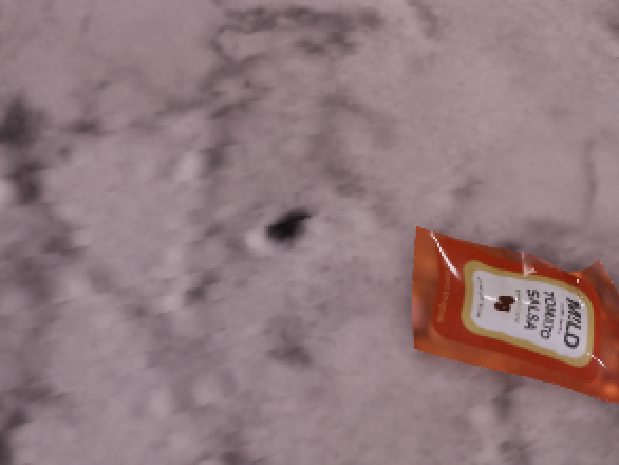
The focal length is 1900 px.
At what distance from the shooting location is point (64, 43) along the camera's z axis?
0.61 m

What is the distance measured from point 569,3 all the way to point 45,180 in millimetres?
174

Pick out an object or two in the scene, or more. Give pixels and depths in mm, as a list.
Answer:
- sachet (607, 354): 537 mm

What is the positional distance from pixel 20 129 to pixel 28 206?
0.03 meters

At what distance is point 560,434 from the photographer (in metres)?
0.53

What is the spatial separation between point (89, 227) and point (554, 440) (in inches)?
6.14

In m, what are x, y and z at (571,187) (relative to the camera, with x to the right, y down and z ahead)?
(0.079, -0.014, 0.569)

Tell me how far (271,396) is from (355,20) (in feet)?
0.43

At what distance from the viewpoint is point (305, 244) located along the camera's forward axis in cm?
57.0

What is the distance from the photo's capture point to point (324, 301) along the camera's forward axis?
0.56 metres

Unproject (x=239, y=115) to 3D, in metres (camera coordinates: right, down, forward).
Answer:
(-0.022, -0.037, 0.594)

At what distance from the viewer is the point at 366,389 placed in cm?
54.6

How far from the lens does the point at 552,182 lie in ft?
1.87

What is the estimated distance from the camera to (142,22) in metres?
0.61

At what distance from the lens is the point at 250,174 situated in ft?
1.92
